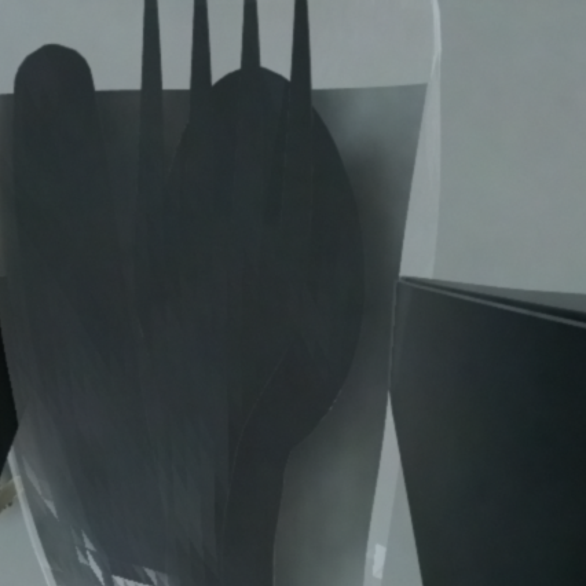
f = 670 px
How far does the camera sit from the surface at <447, 255>, in mm? Leave out the unit.
=> 204
Compared to the surface at <583, 509>, how much farther from the lens is the surface at <516, 59>, in mm? Leave out the unit.
=> 155
Guess how far the surface at <8, 418> is from the lens. (Unit: mm) Leave out the unit.
=> 85
Next, the distance between the surface at <8, 418> and the surface at <583, 509>. (Unit: mm) Leave out the unit.
=> 75
